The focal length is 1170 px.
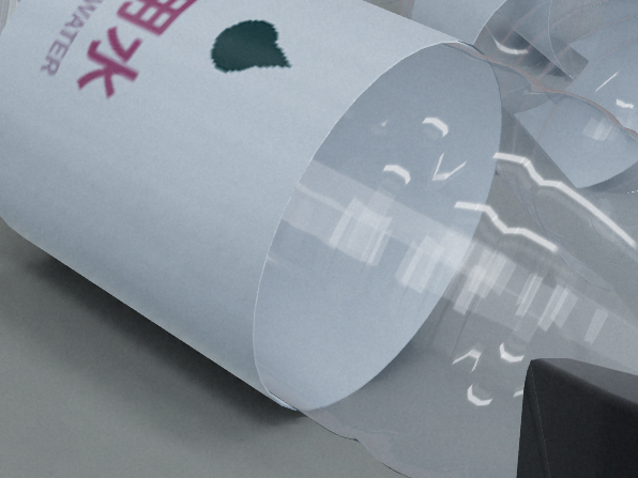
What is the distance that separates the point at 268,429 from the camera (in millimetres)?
172

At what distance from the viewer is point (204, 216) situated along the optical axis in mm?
153

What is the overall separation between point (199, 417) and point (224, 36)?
0.180ft

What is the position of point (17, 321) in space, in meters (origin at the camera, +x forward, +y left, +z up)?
(0.182, 0.047, -0.013)

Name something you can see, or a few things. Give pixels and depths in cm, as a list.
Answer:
- clear water bottle [150, 132]: 15.9 cm

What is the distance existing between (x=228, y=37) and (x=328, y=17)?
14mm

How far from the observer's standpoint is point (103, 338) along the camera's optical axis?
0.184 metres

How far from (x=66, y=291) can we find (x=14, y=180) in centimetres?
2.5

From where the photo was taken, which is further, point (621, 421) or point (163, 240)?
point (163, 240)

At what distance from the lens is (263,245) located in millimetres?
148

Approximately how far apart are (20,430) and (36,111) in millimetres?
46

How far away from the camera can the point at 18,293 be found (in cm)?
19.0

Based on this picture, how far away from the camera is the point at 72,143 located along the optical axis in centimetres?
16.6

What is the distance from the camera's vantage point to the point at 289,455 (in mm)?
167

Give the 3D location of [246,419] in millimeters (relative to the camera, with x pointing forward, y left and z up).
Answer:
(173, 11, -27)

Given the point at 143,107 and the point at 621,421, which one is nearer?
the point at 621,421

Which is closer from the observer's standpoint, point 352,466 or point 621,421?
point 621,421

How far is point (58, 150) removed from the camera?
168 mm
